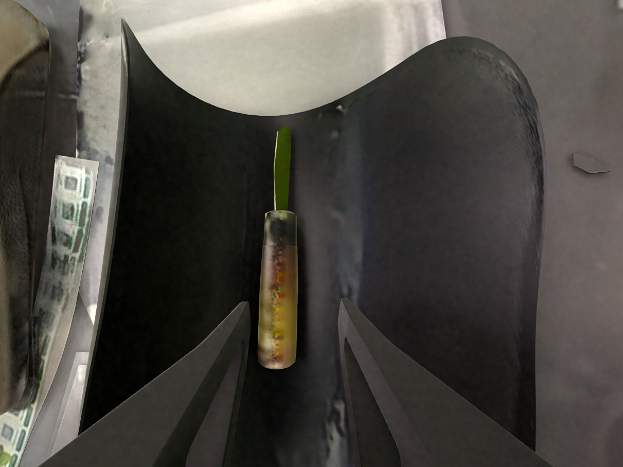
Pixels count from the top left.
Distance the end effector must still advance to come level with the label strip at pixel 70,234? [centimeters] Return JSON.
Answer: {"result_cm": 11.7}
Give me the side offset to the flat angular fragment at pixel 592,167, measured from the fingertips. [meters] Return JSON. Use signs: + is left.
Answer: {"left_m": -0.198}
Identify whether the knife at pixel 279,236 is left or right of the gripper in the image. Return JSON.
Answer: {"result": "left"}
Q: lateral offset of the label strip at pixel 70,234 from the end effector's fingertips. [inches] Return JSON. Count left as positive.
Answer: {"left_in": 7.4}
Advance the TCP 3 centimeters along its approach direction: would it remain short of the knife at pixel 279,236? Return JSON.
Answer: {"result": true}
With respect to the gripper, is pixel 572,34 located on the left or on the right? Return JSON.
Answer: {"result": "right"}
